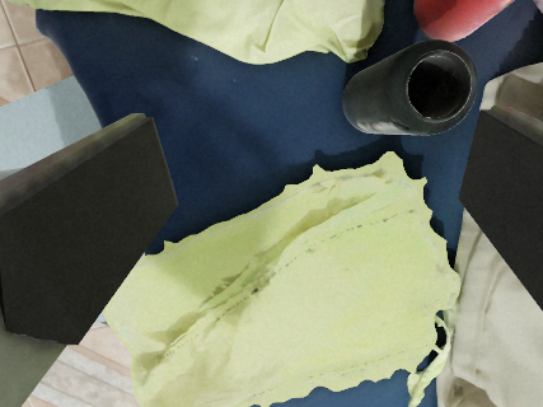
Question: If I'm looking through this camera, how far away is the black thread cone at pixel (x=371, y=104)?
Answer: The distance from the camera to the black thread cone at pixel (x=371, y=104) comes out to 0.184m.

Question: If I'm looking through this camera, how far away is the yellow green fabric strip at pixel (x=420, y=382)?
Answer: The distance from the camera to the yellow green fabric strip at pixel (x=420, y=382) comes out to 0.312m.

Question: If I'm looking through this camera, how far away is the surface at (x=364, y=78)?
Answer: The distance from the camera to the surface at (x=364, y=78) comes out to 0.203m.

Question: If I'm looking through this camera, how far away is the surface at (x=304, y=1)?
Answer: The distance from the camera to the surface at (x=304, y=1) comes out to 0.232m.

